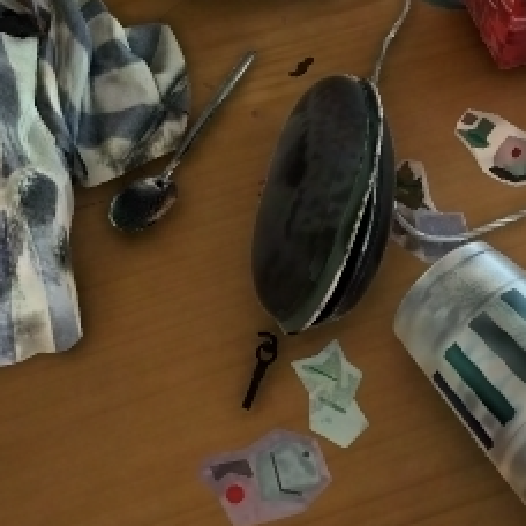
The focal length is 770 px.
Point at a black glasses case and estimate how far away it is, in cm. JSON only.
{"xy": [340, 231], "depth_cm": 38.3}
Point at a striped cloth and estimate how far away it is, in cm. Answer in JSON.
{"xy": [12, 167], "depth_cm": 42.6}
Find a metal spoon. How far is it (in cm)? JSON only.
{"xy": [134, 208], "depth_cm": 46.5}
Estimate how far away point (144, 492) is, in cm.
38.7
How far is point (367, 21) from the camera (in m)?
0.54
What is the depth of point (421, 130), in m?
0.49
